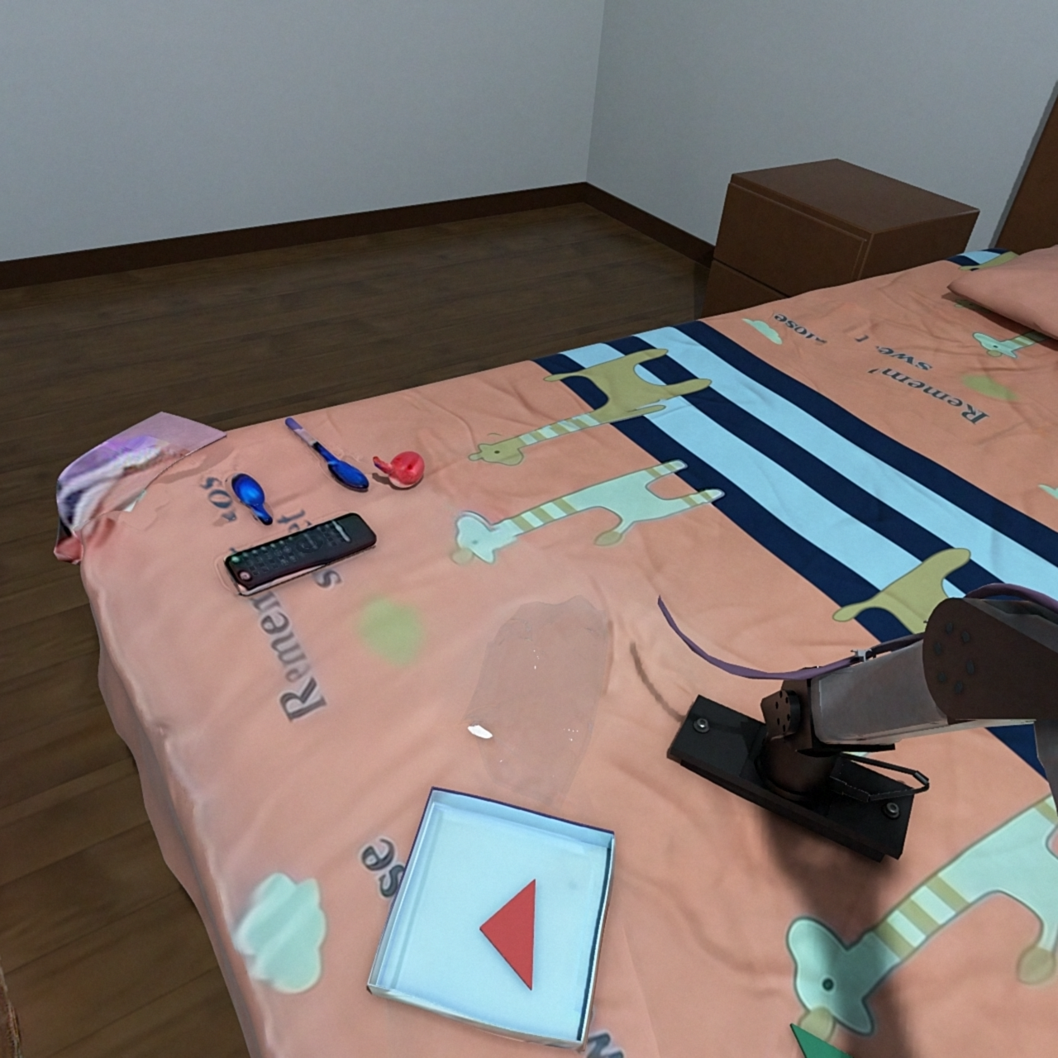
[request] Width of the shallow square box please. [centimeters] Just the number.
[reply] 16.8
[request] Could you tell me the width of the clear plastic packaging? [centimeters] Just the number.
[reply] 12.5
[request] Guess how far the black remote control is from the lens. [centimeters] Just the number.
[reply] 100.1
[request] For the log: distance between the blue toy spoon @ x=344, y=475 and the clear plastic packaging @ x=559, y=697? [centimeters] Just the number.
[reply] 43.9
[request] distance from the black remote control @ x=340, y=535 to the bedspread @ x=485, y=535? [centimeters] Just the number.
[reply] 17.5
